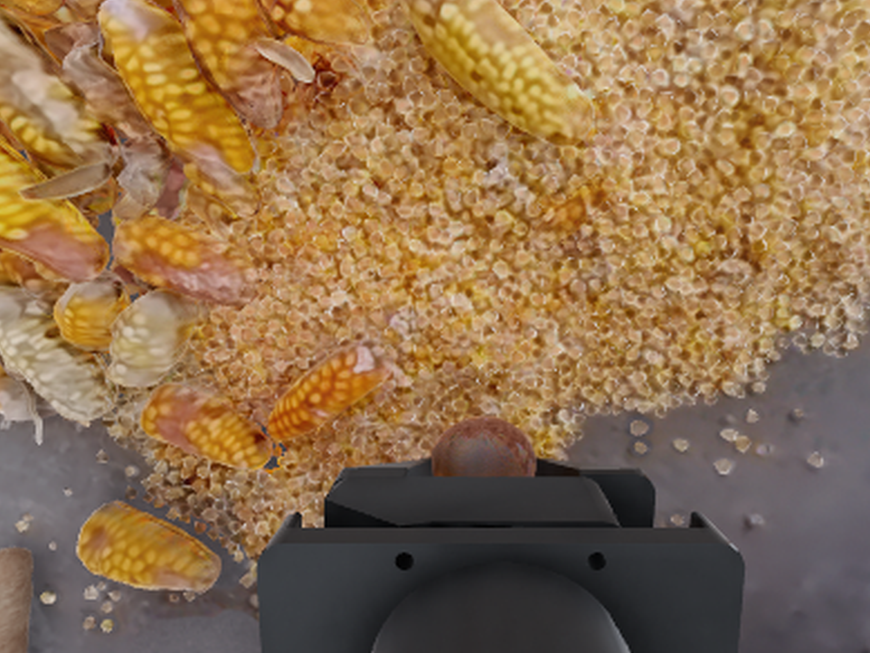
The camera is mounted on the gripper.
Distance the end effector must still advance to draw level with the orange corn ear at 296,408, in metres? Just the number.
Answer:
0.058
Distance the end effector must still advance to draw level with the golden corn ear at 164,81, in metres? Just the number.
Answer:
0.024
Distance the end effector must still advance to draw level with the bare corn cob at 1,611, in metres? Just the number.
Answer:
0.071
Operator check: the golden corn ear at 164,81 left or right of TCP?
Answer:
left
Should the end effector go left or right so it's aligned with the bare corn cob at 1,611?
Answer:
left
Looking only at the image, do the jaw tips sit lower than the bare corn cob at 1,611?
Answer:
no
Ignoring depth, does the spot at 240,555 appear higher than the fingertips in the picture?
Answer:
no
